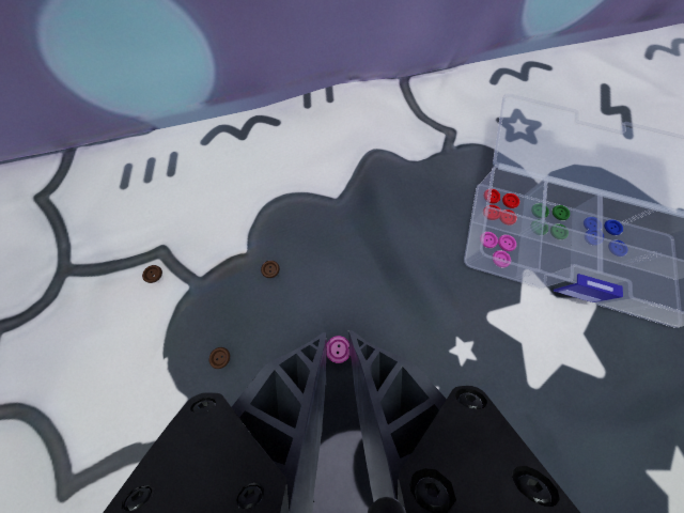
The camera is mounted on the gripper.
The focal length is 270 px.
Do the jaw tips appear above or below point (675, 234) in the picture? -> below
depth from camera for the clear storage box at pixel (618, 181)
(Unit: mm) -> 173
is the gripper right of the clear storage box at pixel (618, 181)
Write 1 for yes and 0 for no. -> 0
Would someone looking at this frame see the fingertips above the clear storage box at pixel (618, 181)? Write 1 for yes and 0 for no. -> 0
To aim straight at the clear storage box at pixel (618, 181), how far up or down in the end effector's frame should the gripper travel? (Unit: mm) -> up: 78
